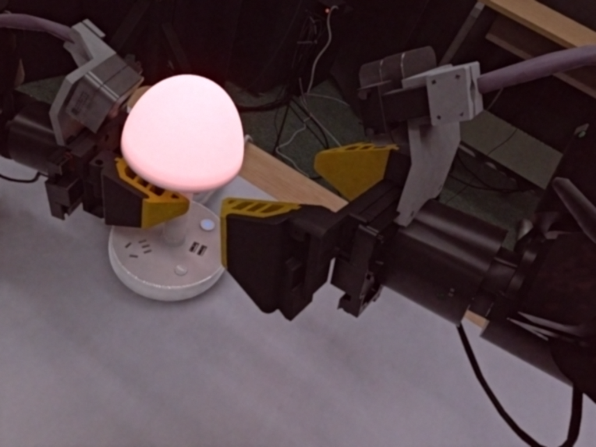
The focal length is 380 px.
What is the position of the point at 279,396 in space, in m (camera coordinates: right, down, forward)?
(-0.017, 0.156, 0.344)

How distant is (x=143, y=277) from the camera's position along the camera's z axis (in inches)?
13.55

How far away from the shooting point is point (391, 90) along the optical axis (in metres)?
0.17

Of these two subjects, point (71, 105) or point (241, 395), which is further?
point (241, 395)

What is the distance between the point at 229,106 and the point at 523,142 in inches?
63.14

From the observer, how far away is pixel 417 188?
0.18 meters

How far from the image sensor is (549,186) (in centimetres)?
19.3

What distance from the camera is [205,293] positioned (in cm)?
38.6

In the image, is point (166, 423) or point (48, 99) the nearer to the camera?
point (166, 423)

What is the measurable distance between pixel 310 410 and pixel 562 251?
0.923 feet

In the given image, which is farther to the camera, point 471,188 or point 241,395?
point 471,188

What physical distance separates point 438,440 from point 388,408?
0.181ft

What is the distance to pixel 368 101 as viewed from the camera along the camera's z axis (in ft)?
0.56

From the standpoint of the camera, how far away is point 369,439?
344 millimetres

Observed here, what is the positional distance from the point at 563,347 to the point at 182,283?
0.30m

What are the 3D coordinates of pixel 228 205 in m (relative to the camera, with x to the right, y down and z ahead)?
(-0.039, -0.010, 0.212)

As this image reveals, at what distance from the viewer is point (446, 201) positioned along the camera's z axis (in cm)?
176.9

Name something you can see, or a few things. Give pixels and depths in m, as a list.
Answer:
- table lamp (168, 146): 0.255 m
